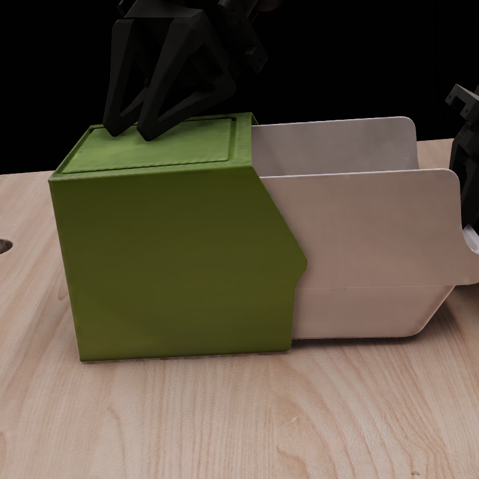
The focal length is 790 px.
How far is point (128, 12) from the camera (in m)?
0.557
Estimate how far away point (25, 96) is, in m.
1.833
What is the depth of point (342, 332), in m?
0.497
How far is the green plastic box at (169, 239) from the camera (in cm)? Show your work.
Real size: about 14.1 cm
Edges: (60, 249), (290, 229)
Apparent size = sqrt((290 - 60)^2 + (249 - 229)^2) = 231 px
Distance = focal length * real size / apparent size = 790 * 14.1 / 231 = 48.2 cm
